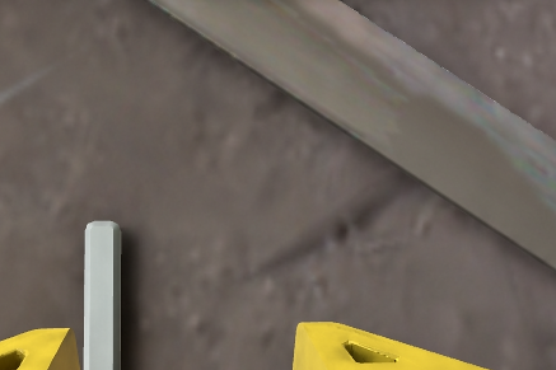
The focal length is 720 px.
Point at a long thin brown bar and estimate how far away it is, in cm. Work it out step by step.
Location: (319, 46)
Endpoints: (370, 151), (430, 59)
Size in pixels = √((430 − 370)² + (151 − 59)²) = 110 px
Actual size ≈ 2.4 cm
Depth = focal length × actual size ÷ size in pixels = 720 × 2.4 ÷ 110 = 15.7 cm
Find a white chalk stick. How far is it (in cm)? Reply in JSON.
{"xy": [101, 256], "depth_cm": 14.5}
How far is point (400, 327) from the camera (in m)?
0.15
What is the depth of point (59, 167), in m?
0.15
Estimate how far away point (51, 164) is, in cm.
15.3
